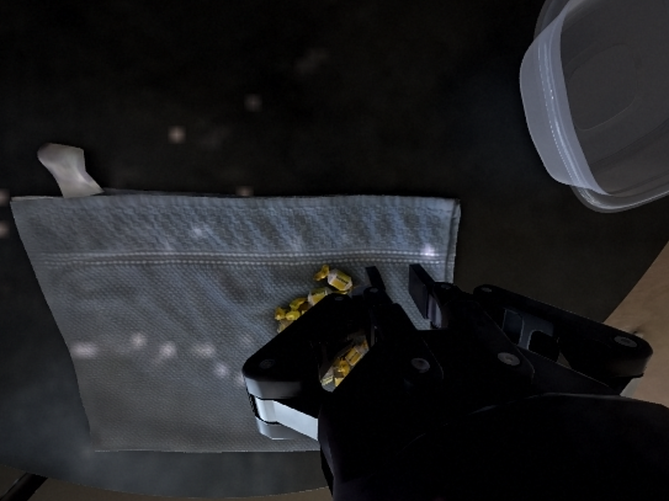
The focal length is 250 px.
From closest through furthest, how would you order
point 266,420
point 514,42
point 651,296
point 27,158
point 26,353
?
point 266,420 → point 514,42 → point 27,158 → point 26,353 → point 651,296

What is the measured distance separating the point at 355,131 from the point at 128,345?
33.4cm

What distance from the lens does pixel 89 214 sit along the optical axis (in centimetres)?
24.7

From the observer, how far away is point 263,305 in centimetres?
26.3

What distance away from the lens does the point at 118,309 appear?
0.275 m

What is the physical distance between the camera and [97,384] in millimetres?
306

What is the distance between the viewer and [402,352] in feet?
0.229

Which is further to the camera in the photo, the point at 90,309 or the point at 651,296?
the point at 651,296

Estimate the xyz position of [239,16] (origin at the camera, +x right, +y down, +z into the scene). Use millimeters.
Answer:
(-69, -174, 206)

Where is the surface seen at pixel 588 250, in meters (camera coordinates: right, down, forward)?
(0.269, 0.002, 0.240)

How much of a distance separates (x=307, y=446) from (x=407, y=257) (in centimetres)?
28.8

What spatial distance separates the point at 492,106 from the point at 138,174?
31.7 cm

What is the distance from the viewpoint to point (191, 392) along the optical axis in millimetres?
306

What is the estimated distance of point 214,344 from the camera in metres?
0.283

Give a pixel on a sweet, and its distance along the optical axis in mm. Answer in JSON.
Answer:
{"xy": [334, 276], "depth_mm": 239}

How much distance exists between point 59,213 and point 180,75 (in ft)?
0.558

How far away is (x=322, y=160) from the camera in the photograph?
0.755 ft

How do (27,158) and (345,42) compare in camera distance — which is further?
(27,158)
